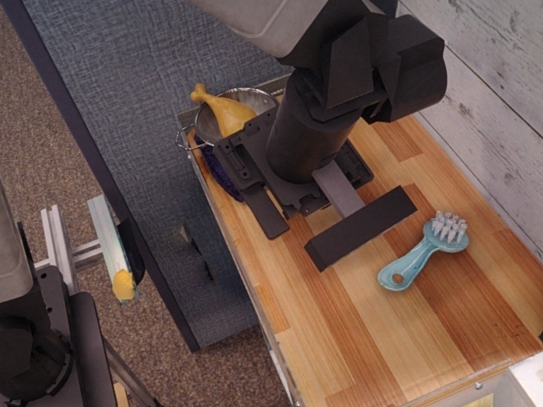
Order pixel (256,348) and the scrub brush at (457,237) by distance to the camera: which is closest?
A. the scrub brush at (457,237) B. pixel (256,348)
A
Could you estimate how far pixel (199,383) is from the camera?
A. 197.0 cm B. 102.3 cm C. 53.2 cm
B
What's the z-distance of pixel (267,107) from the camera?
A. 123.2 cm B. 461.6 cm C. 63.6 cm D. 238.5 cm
C
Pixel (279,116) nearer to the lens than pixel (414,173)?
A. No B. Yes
B
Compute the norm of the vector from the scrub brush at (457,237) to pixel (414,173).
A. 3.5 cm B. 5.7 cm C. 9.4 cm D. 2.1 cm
C
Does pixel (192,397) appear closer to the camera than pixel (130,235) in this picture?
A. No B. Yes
A
